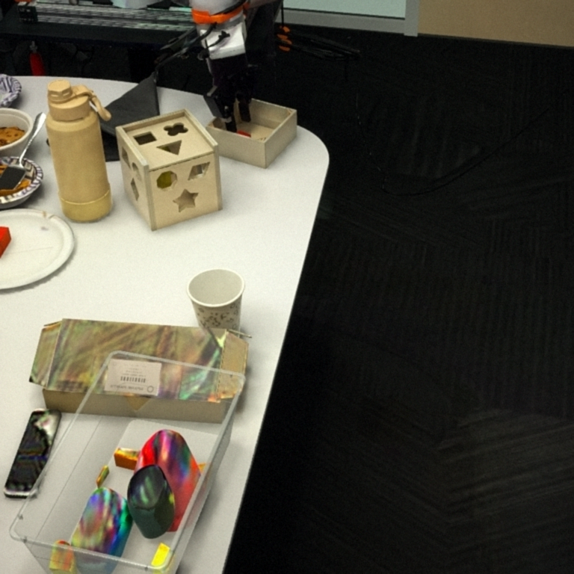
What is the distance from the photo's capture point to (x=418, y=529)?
2.267m

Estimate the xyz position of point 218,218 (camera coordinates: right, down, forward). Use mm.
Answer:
(-123, -123, 1897)

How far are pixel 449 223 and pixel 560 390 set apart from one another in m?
0.707

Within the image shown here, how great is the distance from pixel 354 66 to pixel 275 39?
4.095ft

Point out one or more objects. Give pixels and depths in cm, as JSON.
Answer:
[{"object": "white paper plate", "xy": [51, 241], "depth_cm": 185.4}, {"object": "paper cup", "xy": [219, 294], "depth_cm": 165.1}, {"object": "tan water bottle", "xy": [78, 138], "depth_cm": 178.1}, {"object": "metal serving utensil", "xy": [17, 175], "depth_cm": 196.9}, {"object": "black phone", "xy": [21, 479], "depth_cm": 143.9}, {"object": "wooden toy box", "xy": [144, 173], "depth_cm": 179.0}]

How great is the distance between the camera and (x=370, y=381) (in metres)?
2.606

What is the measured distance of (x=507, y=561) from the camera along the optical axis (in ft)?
7.219

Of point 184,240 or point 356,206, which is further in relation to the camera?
point 356,206

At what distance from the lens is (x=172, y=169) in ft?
5.945

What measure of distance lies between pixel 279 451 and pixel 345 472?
16.4 centimetres

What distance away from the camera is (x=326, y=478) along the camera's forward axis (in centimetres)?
237.7

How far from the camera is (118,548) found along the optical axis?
1.333 metres

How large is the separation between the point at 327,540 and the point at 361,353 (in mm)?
581

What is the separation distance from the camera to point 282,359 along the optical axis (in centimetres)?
267.0

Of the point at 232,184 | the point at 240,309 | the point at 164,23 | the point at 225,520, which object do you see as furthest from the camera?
the point at 164,23

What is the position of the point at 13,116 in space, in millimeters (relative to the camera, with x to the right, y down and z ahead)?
(-542, -336, 2084)

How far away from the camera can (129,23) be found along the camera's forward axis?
2.253 m

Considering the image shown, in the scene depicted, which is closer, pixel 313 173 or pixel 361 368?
pixel 313 173
